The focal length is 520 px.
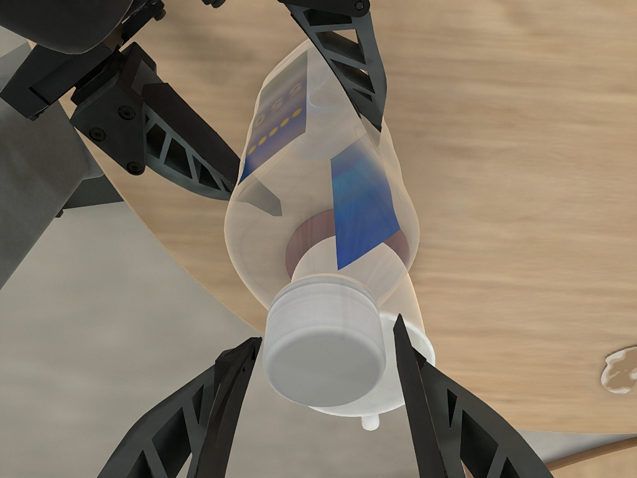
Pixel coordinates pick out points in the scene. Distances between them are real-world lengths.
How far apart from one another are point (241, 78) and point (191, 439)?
0.249 m

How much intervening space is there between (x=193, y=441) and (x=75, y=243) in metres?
1.397

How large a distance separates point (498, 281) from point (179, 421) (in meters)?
0.339

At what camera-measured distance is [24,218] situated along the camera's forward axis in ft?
1.376

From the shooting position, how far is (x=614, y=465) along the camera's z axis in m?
0.560

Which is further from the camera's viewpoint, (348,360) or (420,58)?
(420,58)

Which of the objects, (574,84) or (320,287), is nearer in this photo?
(320,287)

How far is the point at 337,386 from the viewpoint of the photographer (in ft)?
0.452

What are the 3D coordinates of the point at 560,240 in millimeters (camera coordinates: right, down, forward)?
(180, 1, 385)

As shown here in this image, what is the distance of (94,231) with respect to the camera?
133.8cm

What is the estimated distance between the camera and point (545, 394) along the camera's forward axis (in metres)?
0.489

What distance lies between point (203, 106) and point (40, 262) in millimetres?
1280

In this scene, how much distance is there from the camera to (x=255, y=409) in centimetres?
176.7

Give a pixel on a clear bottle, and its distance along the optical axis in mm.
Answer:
(324, 162), 161 mm

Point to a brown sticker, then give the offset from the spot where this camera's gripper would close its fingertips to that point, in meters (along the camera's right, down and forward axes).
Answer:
(614, 381), offset (0.270, 0.105, 0.328)

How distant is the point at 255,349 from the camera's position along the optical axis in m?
0.139

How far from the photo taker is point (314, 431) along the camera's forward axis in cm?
183.8

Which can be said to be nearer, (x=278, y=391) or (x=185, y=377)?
(x=278, y=391)

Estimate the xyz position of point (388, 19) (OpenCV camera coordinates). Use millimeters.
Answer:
(40, -125, 294)
